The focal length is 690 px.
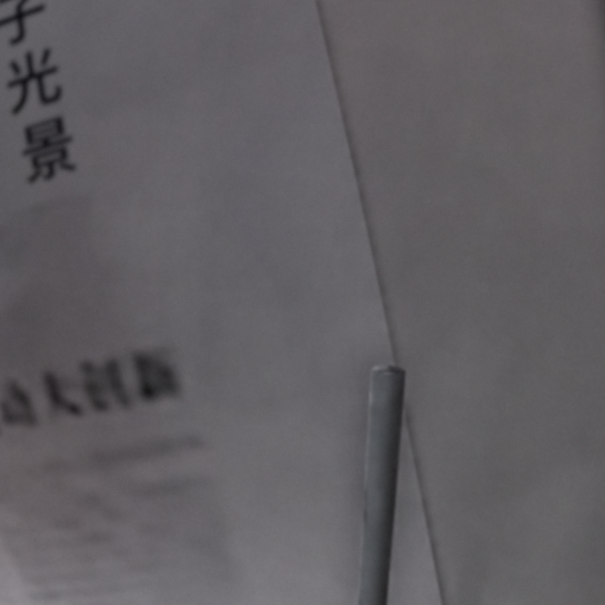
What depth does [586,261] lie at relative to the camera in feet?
0.370

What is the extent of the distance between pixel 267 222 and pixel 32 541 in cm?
8.4

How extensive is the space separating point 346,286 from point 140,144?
44mm

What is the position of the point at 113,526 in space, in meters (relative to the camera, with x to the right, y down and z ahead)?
(-0.039, 0.044, 0.132)

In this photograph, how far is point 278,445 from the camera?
124 mm

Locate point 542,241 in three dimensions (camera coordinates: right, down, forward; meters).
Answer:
(0.040, -0.011, 0.113)

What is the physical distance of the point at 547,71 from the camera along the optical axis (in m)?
0.108

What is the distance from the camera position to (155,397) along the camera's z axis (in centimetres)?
12.5

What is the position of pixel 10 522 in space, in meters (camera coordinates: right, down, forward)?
(-0.064, 0.044, 0.134)

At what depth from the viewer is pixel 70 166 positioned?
11.9cm

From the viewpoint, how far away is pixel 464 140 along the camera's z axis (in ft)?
0.367

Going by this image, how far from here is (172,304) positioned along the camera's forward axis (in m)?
0.122

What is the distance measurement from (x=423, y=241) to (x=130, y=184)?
0.169 feet

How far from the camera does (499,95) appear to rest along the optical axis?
110 millimetres

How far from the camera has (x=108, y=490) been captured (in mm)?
130

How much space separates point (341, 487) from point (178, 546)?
0.036 meters
